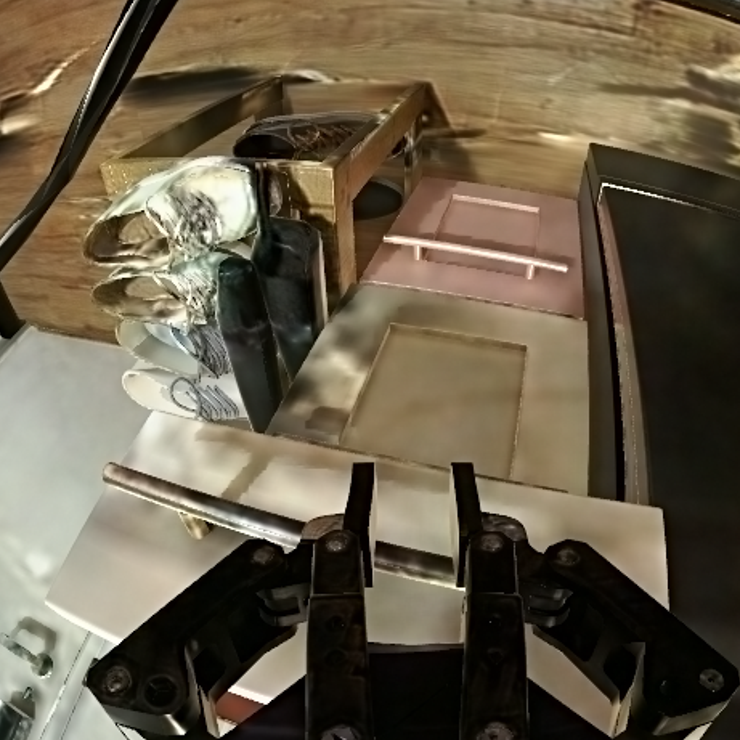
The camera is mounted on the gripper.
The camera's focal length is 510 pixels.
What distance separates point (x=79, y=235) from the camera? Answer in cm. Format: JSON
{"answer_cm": 119.2}

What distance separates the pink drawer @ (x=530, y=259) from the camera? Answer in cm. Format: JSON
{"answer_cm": 50.8}

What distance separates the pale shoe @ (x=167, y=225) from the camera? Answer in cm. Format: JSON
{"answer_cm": 42.6}

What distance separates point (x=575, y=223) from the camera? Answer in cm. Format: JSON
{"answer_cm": 62.7}

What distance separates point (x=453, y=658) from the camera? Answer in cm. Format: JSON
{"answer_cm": 8.8}

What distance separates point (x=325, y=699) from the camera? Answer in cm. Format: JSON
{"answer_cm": 7.3}

